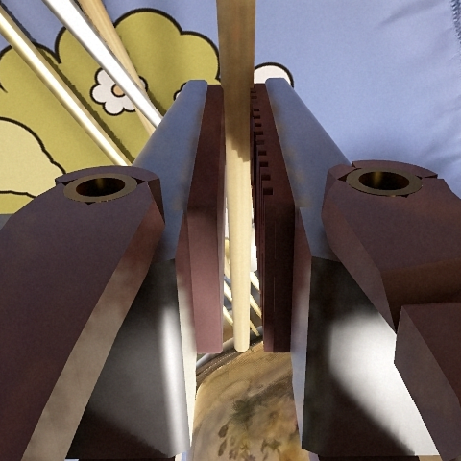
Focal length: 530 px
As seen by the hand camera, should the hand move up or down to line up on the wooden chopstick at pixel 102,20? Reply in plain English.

Pointing the TCP at the wooden chopstick at pixel 102,20 means moving it in the image up.

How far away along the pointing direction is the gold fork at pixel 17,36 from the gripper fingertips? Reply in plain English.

The gold fork at pixel 17,36 lies ahead of the gripper tips, along the gripper axis, by 6.5 centimeters.

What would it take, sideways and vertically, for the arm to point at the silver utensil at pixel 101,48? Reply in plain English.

Getting the TCP in line with the silver utensil at pixel 101,48 takes 4.1 centimeters to the left and 0.6 centimeters up.

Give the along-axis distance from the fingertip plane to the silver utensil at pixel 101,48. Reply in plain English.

The remaining forward travel before the fingers are even with the silver utensil at pixel 101,48 is 6.7 centimeters.

